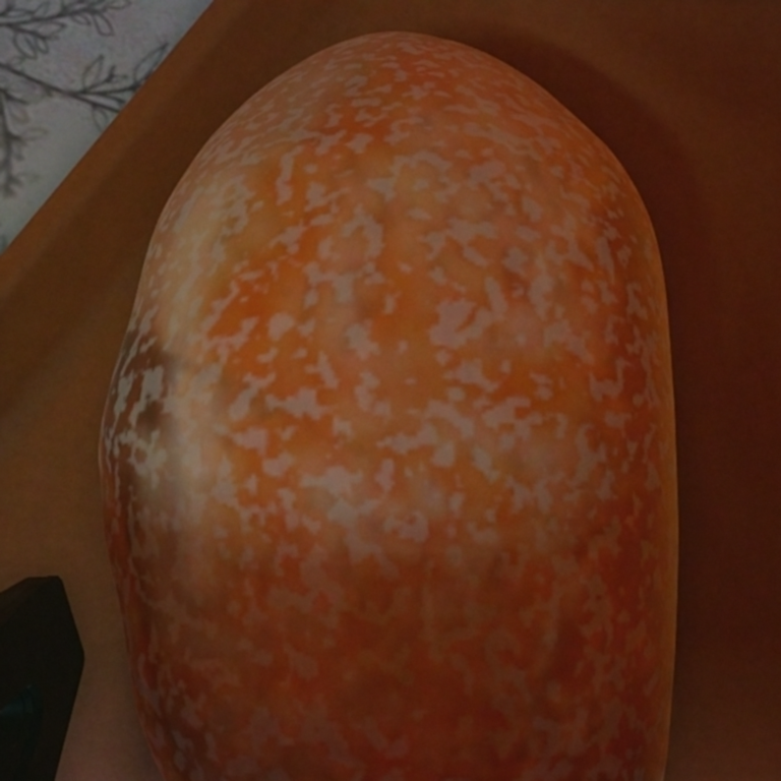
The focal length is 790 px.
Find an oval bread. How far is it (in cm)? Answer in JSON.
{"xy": [399, 339], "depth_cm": 7.1}
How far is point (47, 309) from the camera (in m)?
0.12
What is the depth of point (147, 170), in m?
0.13
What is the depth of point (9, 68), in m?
0.14
